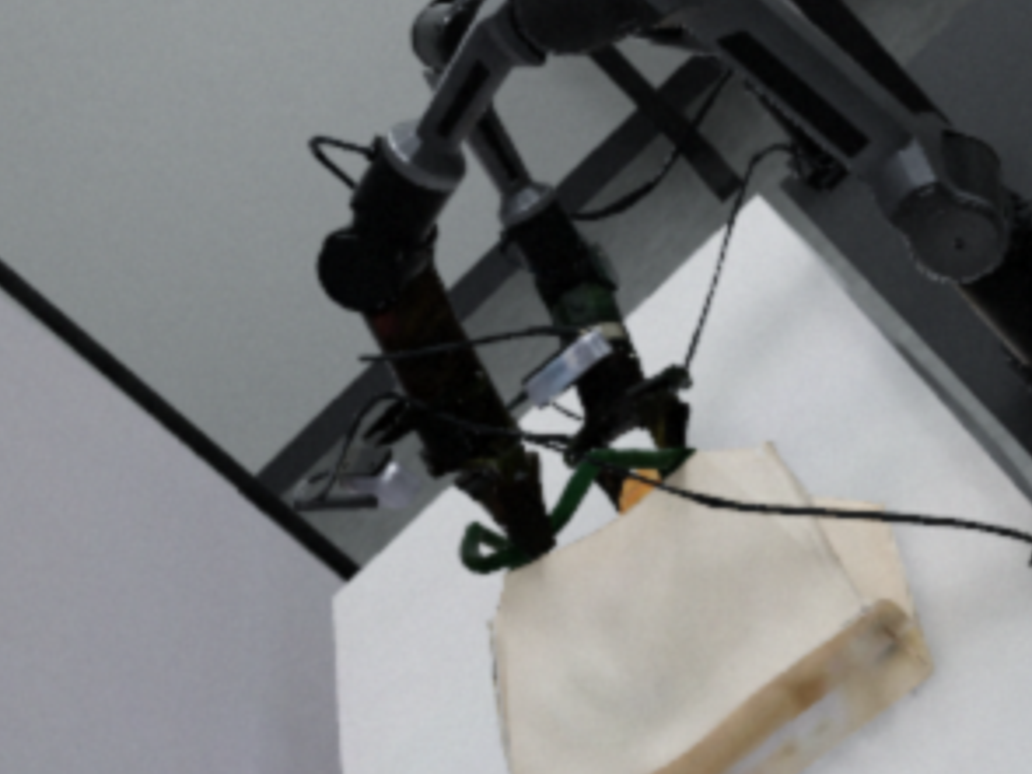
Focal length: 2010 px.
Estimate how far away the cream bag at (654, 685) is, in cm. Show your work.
True span ~ 32.2 cm
Opposite edges: (497, 718), (923, 629)
Apparent span = sqrt((923 - 497)**2 + (718 - 629)**2) = 435 px
Distance = focal length * true span / apparent span = 2010 * 32.2 / 435 = 148.8 cm
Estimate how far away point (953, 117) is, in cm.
180.6
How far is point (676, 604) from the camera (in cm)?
147.8
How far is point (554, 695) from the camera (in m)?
1.473
